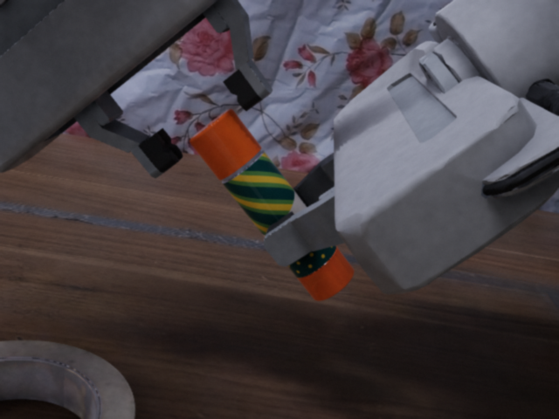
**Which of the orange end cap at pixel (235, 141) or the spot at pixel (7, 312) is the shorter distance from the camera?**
orange end cap at pixel (235, 141)

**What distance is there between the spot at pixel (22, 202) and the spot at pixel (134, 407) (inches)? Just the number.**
13.1

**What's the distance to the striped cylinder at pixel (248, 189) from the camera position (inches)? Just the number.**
11.1

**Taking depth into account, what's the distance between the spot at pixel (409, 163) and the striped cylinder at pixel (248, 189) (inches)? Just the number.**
4.0

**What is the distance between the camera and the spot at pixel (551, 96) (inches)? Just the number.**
8.1

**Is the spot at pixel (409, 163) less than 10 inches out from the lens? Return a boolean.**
True

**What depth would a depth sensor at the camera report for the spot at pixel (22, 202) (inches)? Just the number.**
21.3

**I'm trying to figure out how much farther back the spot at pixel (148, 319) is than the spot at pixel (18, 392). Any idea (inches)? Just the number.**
3.5

